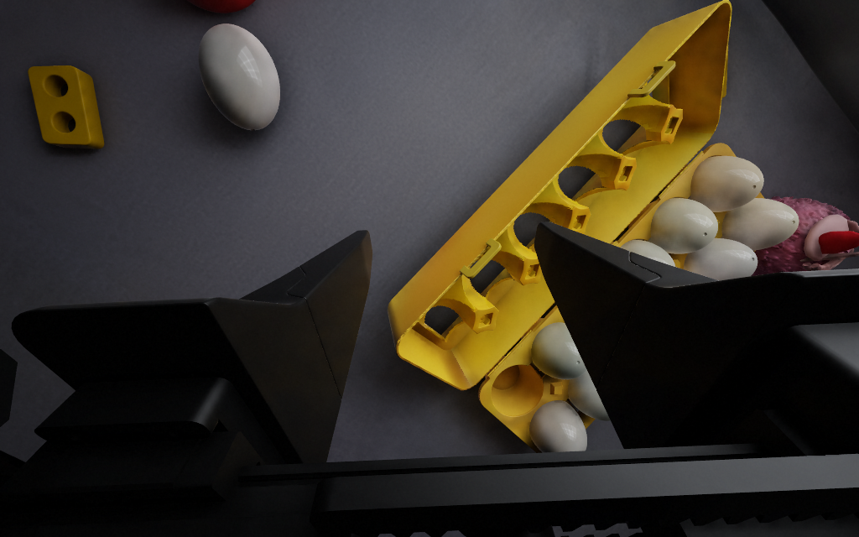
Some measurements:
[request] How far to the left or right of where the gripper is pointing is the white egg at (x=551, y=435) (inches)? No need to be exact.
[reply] 3 in right
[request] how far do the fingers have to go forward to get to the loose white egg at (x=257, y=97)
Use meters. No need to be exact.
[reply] 0.10 m
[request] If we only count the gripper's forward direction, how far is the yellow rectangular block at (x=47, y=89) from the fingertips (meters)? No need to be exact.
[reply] 0.11 m
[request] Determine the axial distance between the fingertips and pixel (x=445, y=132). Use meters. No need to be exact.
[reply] 0.14 m
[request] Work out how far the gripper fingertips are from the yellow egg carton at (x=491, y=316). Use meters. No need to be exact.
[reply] 0.10 m
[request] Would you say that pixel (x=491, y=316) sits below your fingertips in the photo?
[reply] yep
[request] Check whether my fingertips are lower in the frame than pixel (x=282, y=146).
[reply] yep
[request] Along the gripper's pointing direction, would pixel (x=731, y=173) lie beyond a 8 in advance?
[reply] nope
